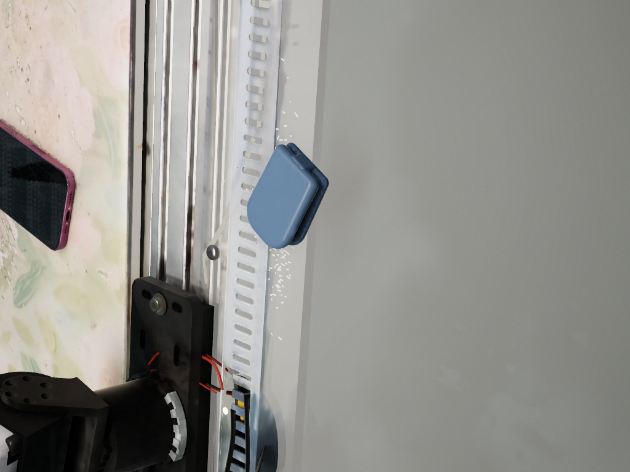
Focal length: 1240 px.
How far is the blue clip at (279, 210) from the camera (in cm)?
82.2
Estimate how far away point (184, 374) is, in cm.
87.8
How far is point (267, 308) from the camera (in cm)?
84.1
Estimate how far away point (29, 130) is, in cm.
102.1
